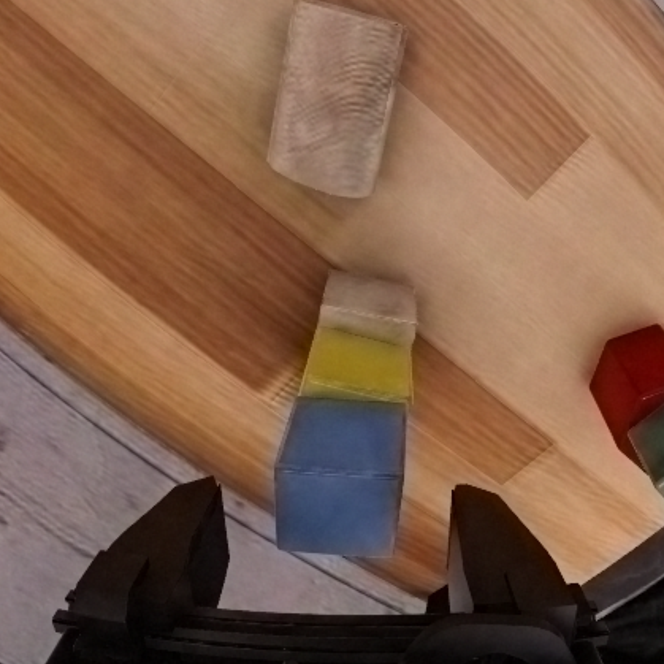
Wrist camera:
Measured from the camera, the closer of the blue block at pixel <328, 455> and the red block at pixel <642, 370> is the blue block.
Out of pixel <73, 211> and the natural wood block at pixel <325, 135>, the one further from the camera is pixel <73, 211>.
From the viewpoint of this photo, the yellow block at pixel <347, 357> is 0.167 m away.
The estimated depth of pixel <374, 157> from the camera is 0.161 m.
